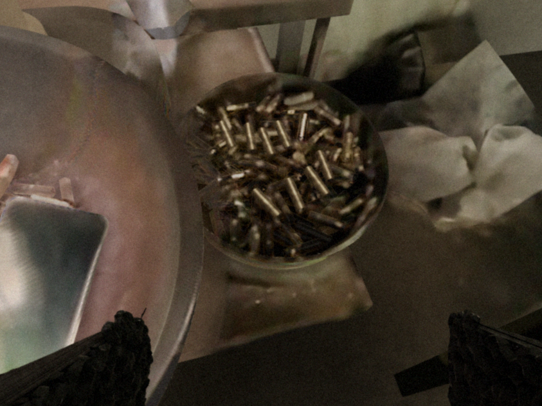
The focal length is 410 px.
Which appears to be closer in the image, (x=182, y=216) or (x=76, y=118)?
(x=182, y=216)

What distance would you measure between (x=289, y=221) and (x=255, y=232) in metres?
0.030

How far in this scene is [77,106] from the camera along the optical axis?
32.6 cm

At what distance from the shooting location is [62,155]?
0.347 m

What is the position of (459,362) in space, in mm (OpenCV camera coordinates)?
(40, 34, 89)

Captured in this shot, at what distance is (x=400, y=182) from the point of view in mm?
789

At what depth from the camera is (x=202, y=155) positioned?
370 mm

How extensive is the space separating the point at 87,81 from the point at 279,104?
0.191 meters

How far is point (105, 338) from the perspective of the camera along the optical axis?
0.235 ft

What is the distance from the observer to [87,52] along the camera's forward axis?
301 mm

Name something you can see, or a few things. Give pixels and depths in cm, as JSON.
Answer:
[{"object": "brass casing", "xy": [297, 200], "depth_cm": 34.9}]

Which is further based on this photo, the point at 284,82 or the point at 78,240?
the point at 284,82

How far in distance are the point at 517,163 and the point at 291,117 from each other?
0.486 metres

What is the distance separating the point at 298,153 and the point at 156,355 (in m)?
0.229

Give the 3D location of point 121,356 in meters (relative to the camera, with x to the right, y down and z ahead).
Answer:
(-0.028, 0.028, 0.075)

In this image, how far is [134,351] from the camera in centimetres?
8.4

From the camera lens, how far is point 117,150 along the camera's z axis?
1.064ft

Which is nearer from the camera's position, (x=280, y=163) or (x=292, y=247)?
(x=292, y=247)
